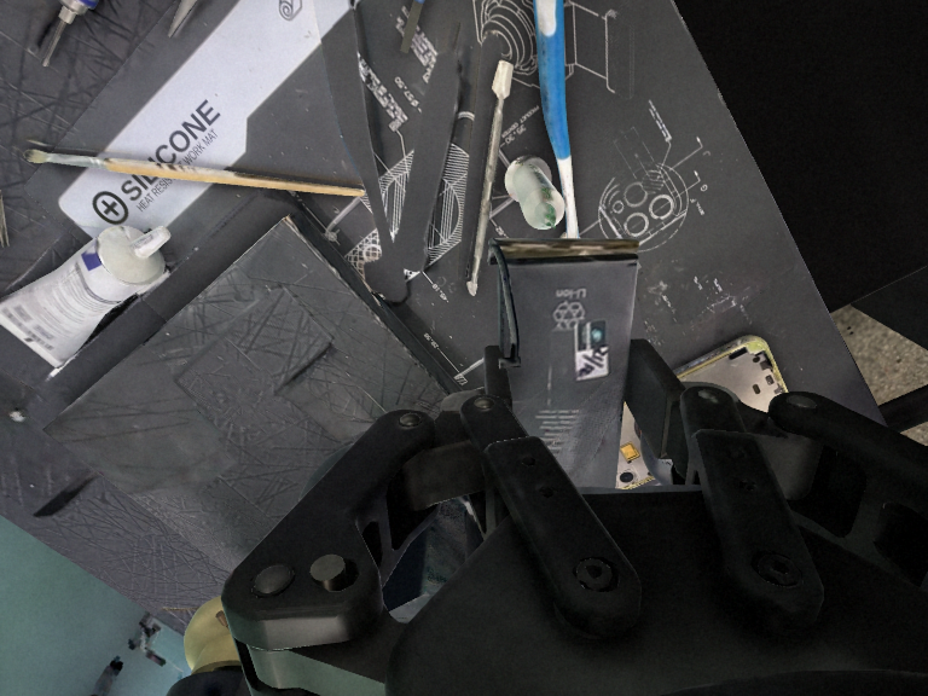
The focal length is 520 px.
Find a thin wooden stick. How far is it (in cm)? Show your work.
Position in the image: (135, 164)
Edge pixels: (24, 154), (364, 192)
Apparent size = √((364 - 24)² + (192 - 154)²) = 342 px
Real size ≈ 19.2 cm
Depth = focal length × real size / apparent size = 520 × 19.2 / 342 = 29.2 cm
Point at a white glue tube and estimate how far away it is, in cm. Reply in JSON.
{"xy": [63, 319], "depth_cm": 31.9}
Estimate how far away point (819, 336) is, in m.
0.339
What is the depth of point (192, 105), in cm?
28.5
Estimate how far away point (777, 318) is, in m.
0.334
